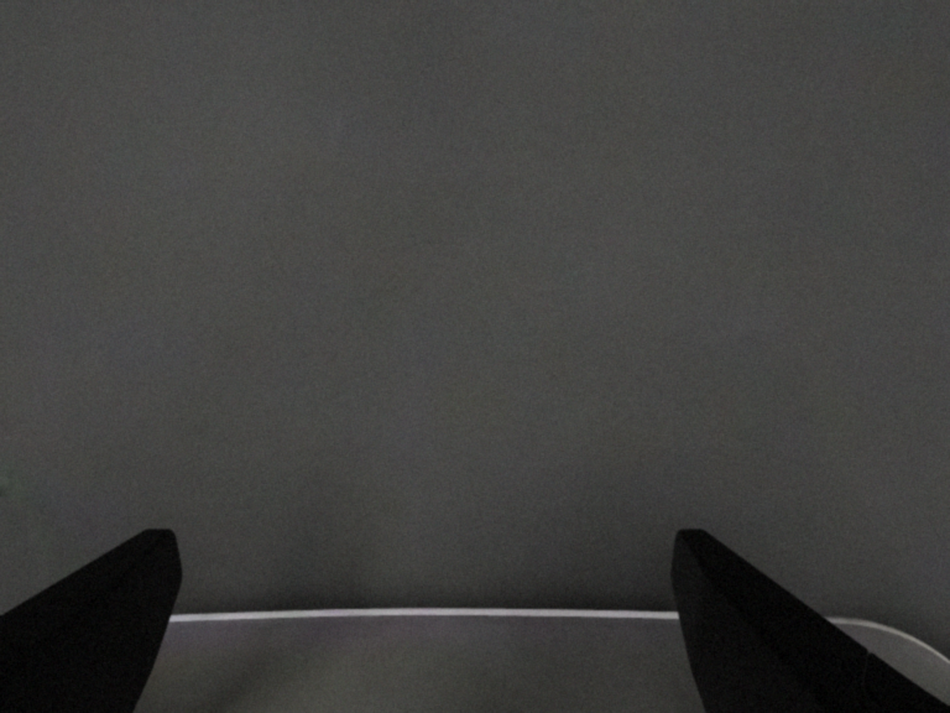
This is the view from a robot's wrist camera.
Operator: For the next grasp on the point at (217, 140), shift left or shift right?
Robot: Left
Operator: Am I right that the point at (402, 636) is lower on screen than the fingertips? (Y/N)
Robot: Y
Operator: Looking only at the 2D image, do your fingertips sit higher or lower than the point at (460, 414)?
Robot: Lower
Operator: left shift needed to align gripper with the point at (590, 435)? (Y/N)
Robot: N
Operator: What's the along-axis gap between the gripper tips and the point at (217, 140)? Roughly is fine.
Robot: 10 cm
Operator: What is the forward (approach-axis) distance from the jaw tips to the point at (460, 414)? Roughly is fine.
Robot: 6 cm
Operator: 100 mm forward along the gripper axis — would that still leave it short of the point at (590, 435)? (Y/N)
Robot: N
